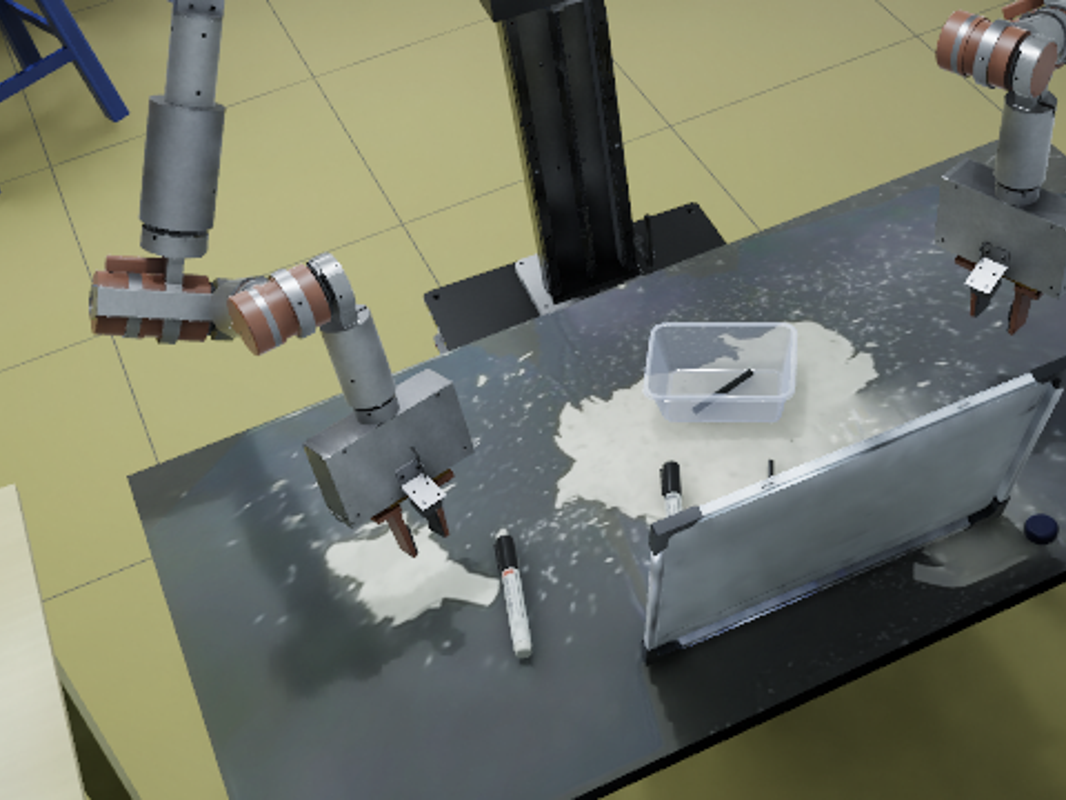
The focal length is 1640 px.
Edge to edge, the clear plastic box spans 16 centimetres.
Out of the clear plastic box and the small whiteboard, the one further from the camera is the clear plastic box.
